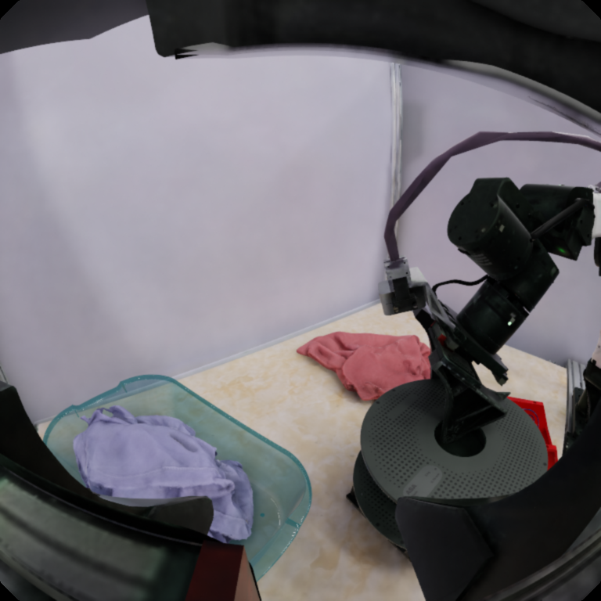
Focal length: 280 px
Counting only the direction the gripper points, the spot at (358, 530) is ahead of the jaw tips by 5.3 inches.
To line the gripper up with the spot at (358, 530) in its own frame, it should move 2.8 inches to the right and 8.7 inches down.
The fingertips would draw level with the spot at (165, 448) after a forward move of 6.9 inches.
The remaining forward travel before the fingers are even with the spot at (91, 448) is 5.8 inches.
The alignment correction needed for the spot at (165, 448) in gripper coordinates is 6.8 inches to the left and 4.8 inches down.
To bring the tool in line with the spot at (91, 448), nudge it left.
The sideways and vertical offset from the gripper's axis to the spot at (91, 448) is 11.0 inches to the left and 5.1 inches down.
